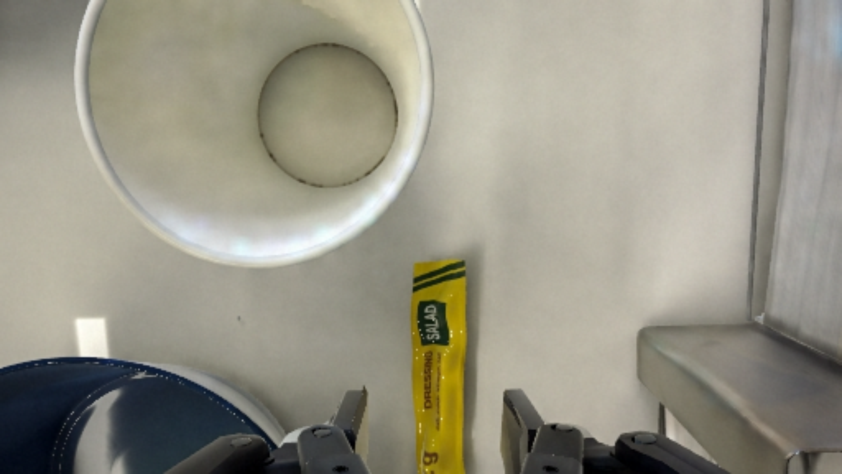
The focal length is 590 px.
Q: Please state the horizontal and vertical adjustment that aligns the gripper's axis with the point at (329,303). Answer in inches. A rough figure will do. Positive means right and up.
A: -2, 1
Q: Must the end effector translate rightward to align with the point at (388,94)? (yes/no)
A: No
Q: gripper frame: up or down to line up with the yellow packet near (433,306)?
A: up
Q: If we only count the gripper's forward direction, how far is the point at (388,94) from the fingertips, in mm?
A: 58
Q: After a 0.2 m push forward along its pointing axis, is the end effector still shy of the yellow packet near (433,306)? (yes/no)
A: No
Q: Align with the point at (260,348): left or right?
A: left
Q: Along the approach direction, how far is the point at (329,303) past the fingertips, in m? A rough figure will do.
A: 0.08
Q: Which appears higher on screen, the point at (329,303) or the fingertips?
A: The point at (329,303)
